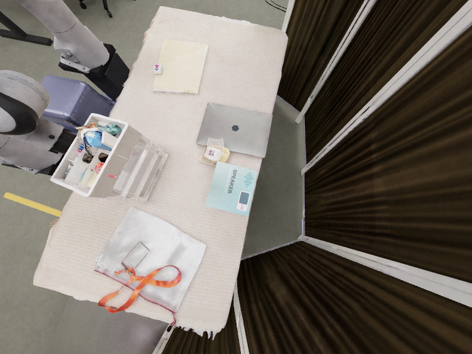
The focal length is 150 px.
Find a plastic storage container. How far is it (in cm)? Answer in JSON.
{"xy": [136, 184], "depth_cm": 52.2}
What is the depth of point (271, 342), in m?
0.440
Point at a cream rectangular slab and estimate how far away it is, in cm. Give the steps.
Position in the image: (174, 55)
Opposite edges: (158, 62), (202, 72)
Apparent size = sqrt((202 - 158)^2 + (72 - 62)^2) = 45 px
True size ≈ 22.0 cm
Depth = focal length * true size / apparent size = 150 * 22.0 / 45 = 73.3 cm
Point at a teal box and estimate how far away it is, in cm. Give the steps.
Position in the image: (232, 188)
Opposite edges: (226, 211), (237, 166)
Apparent size = sqrt((237 - 226)^2 + (211 - 166)^2) = 46 px
True size ≈ 16.0 cm
Depth = focal length * true size / apparent size = 150 * 16.0 / 46 = 52.2 cm
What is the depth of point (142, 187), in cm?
54.5
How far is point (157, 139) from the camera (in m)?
0.657
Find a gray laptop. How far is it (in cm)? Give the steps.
Position in the image: (242, 137)
Opposite edges: (201, 122), (269, 136)
Apparent size = sqrt((269 - 201)^2 + (136 - 122)^2) = 69 px
True size ≈ 29.9 cm
Depth = focal length * true size / apparent size = 150 * 29.9 / 69 = 65.0 cm
